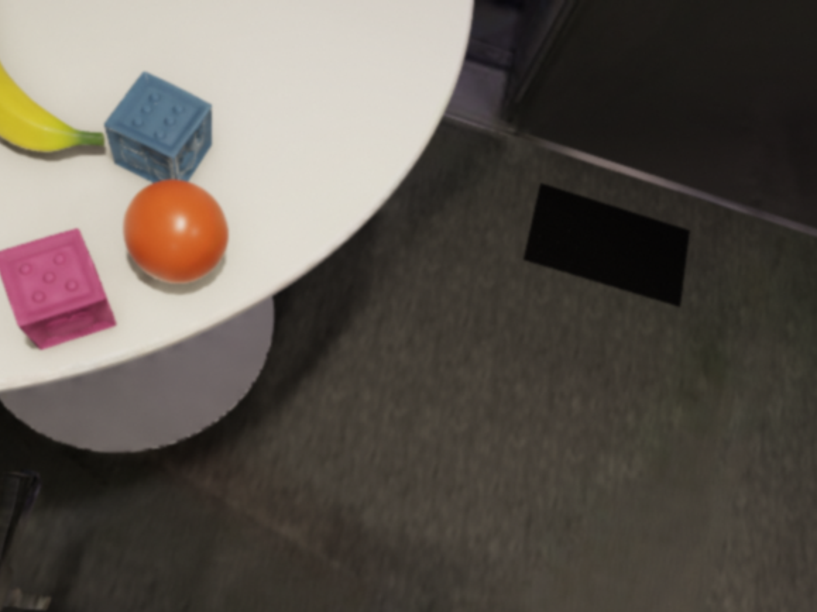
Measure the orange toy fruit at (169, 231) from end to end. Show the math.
Actual size: about 6.9 cm
Edge pixels: (123, 231), (228, 231)
Size in the image = 228 - 123 = 105 px
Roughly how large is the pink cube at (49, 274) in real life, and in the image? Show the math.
Actual size: about 7.4 cm
Edge pixels: (37, 239), (72, 339)
Size in the image = sqrt((72 - 37)^2 + (339 - 239)^2) = 106 px
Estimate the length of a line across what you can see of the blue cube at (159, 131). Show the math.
Actual size: about 7.7 cm
Edge pixels: (114, 109), (205, 154)
Size in the image = sqrt((205 - 114)^2 + (154 - 109)^2) = 102 px
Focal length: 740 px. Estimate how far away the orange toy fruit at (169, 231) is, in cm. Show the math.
Distance = focal length * actual size / size in the image = 740 * 6.9 / 105 = 48.6 cm
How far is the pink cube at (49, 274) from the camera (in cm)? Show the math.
Distance = focal length * actual size / size in the image = 740 * 7.4 / 106 = 51.7 cm
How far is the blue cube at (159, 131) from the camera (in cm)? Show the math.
Distance = focal length * actual size / size in the image = 740 * 7.7 / 102 = 55.9 cm
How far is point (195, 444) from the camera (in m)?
1.546
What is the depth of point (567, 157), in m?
2.011
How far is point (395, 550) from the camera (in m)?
1.569
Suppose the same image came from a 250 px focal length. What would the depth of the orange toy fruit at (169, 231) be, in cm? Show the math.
Distance = focal length * actual size / size in the image = 250 * 6.9 / 105 = 16.4 cm
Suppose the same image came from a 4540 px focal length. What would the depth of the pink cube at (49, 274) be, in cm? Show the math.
Distance = focal length * actual size / size in the image = 4540 * 7.4 / 106 = 316.9 cm
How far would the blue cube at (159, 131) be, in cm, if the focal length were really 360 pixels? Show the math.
Distance = focal length * actual size / size in the image = 360 * 7.7 / 102 = 27.2 cm
